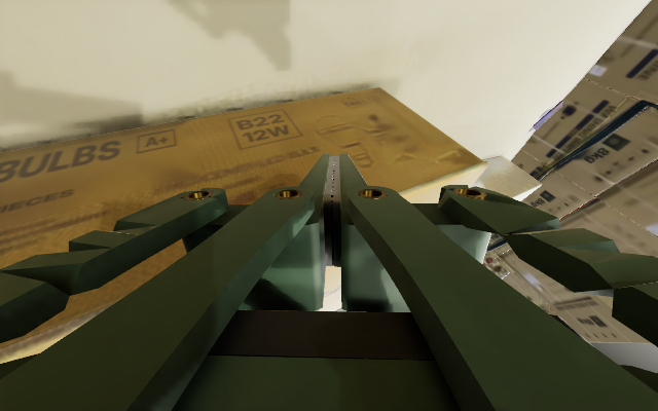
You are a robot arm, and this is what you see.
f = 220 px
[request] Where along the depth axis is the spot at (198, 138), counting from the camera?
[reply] about 18.5 centimetres
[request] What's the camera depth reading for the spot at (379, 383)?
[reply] about 1.8 centimetres
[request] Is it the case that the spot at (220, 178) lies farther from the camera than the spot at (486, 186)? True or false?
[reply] false
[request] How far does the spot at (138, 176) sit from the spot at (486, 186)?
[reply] about 67.1 centimetres
